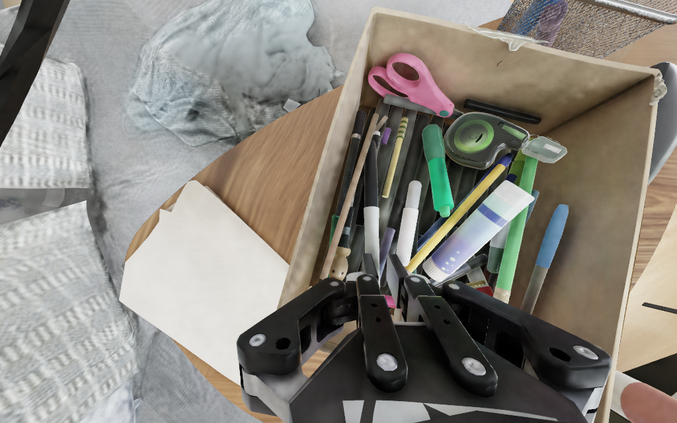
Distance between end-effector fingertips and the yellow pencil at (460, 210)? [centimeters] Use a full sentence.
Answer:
The Euclidean distance from the gripper fingertips to the yellow pencil at (460, 210) is 8.1 centimeters.
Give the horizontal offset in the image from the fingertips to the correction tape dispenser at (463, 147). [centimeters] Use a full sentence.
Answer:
The TCP must translate sideways to align with the correction tape dispenser at (463, 147), by 7.8 centimeters right.
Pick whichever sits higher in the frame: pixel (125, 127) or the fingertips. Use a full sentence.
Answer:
In the frame, pixel (125, 127) appears higher than the fingertips.
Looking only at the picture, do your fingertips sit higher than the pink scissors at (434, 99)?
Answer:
No.
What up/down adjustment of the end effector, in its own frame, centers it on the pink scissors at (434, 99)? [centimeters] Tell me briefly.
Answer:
It's 13.4 centimeters up.
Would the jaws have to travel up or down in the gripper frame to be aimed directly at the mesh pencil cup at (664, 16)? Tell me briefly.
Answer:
The gripper should go up.
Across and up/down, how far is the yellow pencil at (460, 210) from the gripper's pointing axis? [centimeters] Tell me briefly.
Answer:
Move the gripper 6.8 centimeters right and 3.9 centimeters up.
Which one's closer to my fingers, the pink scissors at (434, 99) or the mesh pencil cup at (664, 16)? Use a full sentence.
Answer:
Of the pink scissors and the mesh pencil cup, the one the claw is nearest to is the pink scissors.
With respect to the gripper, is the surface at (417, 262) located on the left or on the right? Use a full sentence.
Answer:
In the photo, the surface at (417, 262) is found to the right of the gripper.
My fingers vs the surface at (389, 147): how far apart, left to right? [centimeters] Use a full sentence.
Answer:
The horizontal offset in the image from the tool tip to the surface at (389, 147) is 1.8 centimeters right.
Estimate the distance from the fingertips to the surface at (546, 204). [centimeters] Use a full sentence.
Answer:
Right now, the surface at (546, 204) is 16.9 centimeters from the gripper tips.
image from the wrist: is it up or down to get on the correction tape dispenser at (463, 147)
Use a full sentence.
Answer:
Judging by the wrist camera, the tool tip reaches alignment with the correction tape dispenser at (463, 147) by moving up.
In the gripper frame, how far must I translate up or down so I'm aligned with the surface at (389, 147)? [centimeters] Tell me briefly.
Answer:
You'd move 9.4 centimeters up.
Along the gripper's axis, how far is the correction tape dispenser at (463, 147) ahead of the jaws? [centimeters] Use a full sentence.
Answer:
Counting only the direction the gripper points, the correction tape dispenser at (463, 147) is ahead of the jaw tips by 4.9 centimeters.
